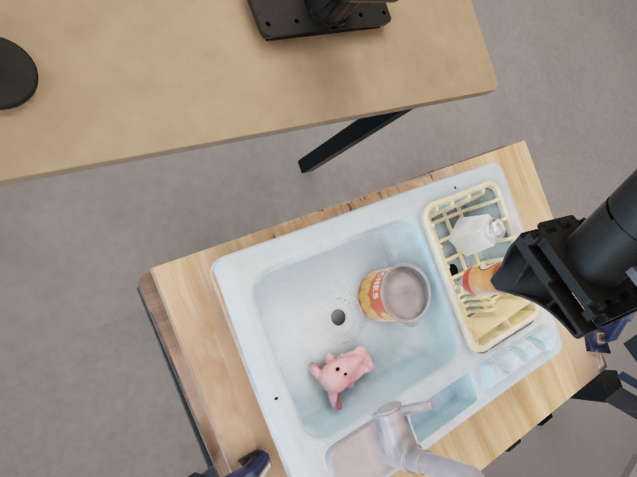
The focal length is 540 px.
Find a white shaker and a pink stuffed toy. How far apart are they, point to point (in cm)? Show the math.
White shaker: pixel (473, 229), depth ≈ 66.0 cm
Pink stuffed toy: pixel (335, 368), depth ≈ 56.1 cm
Offset across the image ≈ 21.6 cm
Depth offset = 66.0 - 56.1 = 9.9 cm
Distance = √(offset across the image² + depth offset²) = √(21.6² + 9.9²) = 23.8 cm
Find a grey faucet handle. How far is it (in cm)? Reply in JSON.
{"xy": [396, 404], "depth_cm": 50.9}
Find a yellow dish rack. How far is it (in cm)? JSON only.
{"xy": [492, 326], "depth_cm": 64.3}
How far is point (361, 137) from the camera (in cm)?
116.3
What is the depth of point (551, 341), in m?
0.68
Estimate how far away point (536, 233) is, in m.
0.46
